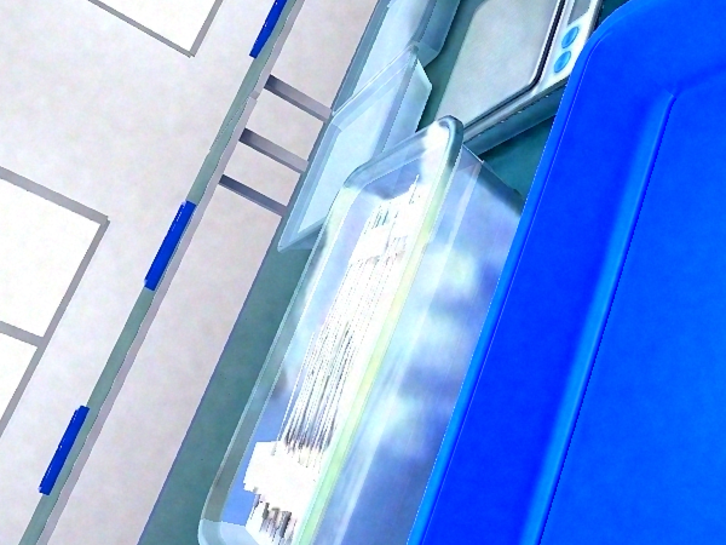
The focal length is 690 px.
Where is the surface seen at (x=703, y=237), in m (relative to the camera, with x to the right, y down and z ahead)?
(0.102, -0.010, 0.205)

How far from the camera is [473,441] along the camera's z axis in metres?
0.218

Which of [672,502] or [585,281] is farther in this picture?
[585,281]

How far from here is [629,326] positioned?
0.710 ft

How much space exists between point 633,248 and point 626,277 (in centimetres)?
1.1

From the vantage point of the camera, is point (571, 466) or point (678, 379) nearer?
point (678, 379)

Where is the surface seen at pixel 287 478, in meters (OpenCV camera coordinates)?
(-0.028, 0.077, 0.259)

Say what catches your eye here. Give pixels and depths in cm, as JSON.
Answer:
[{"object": "white tabbed rod", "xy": [372, 246], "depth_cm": 29.8}]

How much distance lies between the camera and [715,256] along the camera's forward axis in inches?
7.79

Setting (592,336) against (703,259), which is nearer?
(703,259)

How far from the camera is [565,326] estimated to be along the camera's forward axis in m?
0.229

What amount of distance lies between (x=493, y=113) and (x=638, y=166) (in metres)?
0.113

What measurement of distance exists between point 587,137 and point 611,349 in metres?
0.077

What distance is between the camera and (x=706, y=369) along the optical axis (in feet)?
0.603

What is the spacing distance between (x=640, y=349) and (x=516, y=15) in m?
0.228

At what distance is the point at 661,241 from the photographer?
0.221 meters

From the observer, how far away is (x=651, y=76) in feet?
0.817

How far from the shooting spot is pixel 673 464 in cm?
18.0
